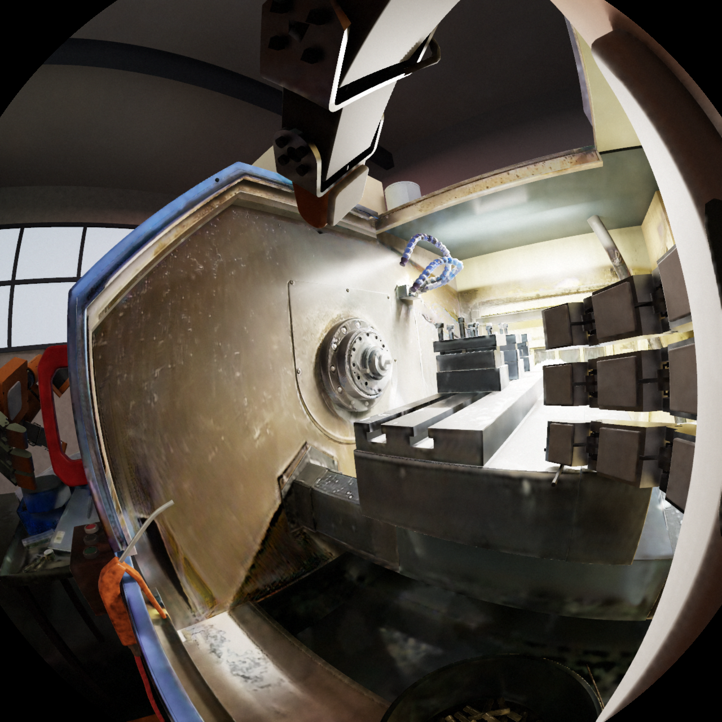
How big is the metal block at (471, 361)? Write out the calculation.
True size ≈ 7.5 cm
Edge pixels: (469, 337), (474, 392)
Size in the image = sqrt((474 - 469)^2 + (392 - 337)^2) = 55 px
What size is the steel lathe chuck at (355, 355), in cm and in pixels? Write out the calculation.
True size ≈ 19.3 cm
Edge pixels: (355, 317), (355, 411)
Size in the image = 411 - 317 = 94 px
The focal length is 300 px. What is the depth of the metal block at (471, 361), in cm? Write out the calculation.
Depth = focal length * true size / size in the image = 300 * 7.5 / 55 = 40.9 cm
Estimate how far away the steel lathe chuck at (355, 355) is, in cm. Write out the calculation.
Depth = focal length * true size / size in the image = 300 * 19.3 / 94 = 61.6 cm
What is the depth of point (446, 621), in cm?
46.3
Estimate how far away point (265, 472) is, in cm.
46.4
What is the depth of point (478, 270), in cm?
103.7
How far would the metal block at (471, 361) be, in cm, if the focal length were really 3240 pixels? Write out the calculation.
Depth = focal length * true size / size in the image = 3240 * 7.5 / 55 = 441.8 cm
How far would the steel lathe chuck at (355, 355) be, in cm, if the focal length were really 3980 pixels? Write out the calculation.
Depth = focal length * true size / size in the image = 3980 * 19.3 / 94 = 817.2 cm
